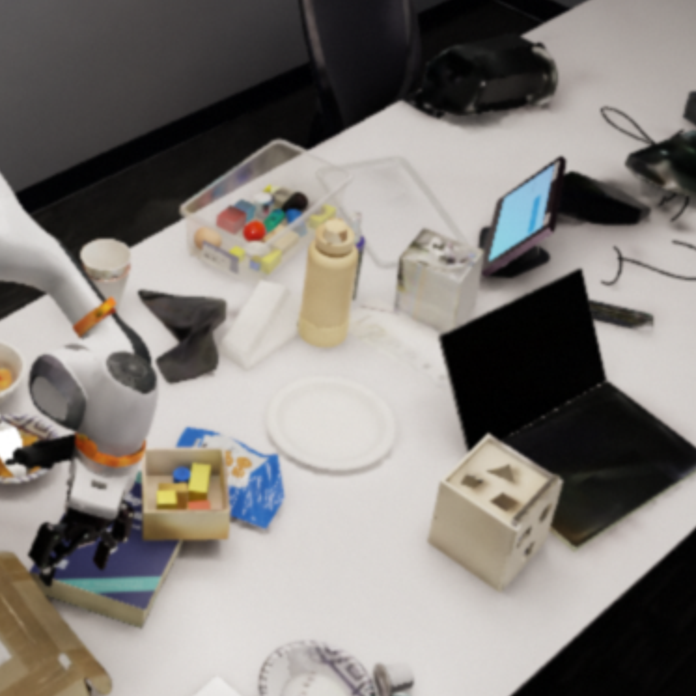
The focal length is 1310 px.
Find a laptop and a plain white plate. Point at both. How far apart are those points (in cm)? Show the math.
Laptop: pixel (573, 441), depth ≈ 224.3 cm
Plain white plate: pixel (318, 424), depth ≈ 224.7 cm
Offset in the image plane ≈ 43.9 cm
Depth offset = 224.7 - 224.3 = 0.4 cm
Total distance = √(offset in the image plane² + depth offset²) = √(43.9² + 0.4²) = 43.9 cm
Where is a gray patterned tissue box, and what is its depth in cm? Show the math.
Position in the image: (441, 288)
Opposite edges: (421, 323), (453, 239)
Size in pixels = √((453 - 421)² + (323 - 239)²) = 90 px
Real size ≈ 16.9 cm
Distance from the camera = focal length × real size / size in pixels = 1310 × 16.9 / 90 = 246.0 cm
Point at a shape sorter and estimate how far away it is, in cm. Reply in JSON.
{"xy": [527, 499], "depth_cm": 197.2}
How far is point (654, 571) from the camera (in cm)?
301.4
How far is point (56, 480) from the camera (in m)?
2.110
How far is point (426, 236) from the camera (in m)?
2.468
